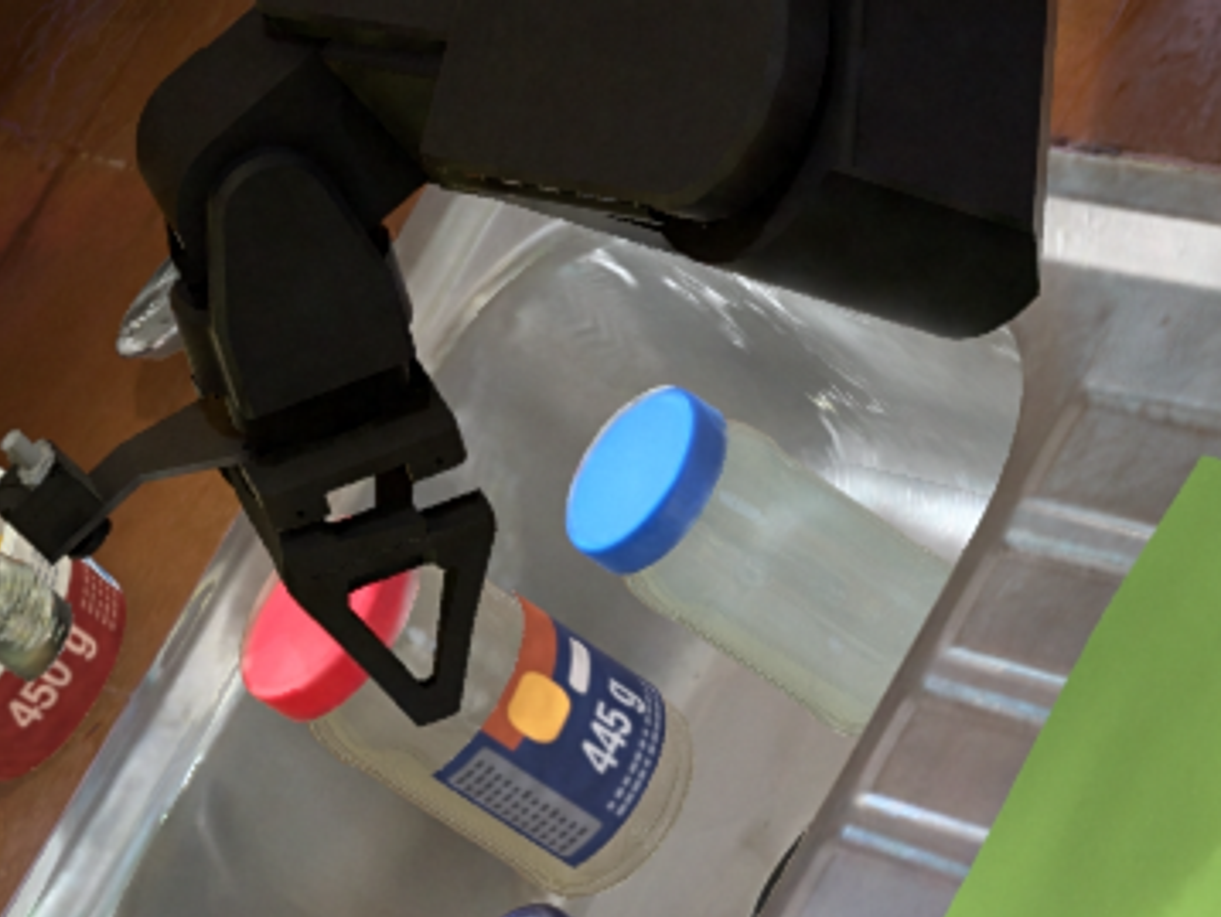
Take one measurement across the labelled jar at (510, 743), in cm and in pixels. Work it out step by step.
True size ≈ 7.4 cm
Edges: (453, 829), (582, 637)
Size in pixels = √((582 - 453)² + (829 - 637)²) = 231 px
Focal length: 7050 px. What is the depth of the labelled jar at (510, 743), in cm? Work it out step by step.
Depth = focal length · true size / size in pixels = 7050 · 7.4 / 231 = 225.8 cm
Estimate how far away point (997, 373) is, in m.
2.40
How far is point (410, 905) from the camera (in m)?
2.62
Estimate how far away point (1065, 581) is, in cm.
220.2
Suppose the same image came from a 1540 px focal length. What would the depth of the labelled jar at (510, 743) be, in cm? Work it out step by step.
Depth = focal length · true size / size in pixels = 1540 · 7.4 / 231 = 49.3 cm
